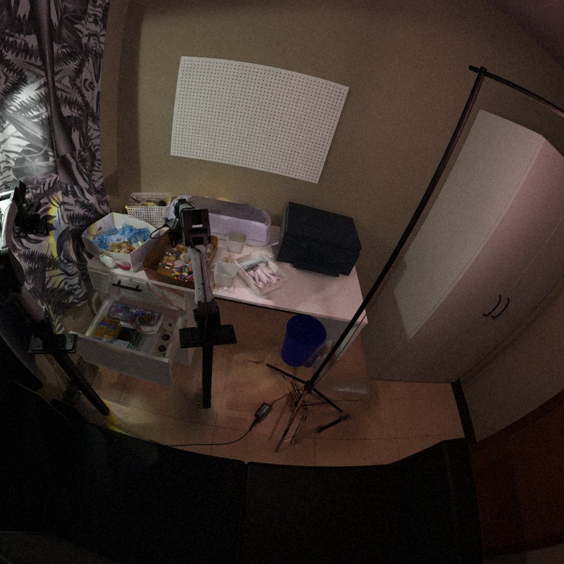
I'd like the distance from the camera to the white drawer near (145, 294). Reply in plain English. -> About 117.6 centimetres.
Compare the depth of the brown cardboard box near (157, 251) and the blue bin near (296, 347). Which is farther? Reply in plain English. -> My answer is the blue bin.
What's the depth to the dark printer near (330, 248)? Reply in plain English. -> It's about 134.2 centimetres away.
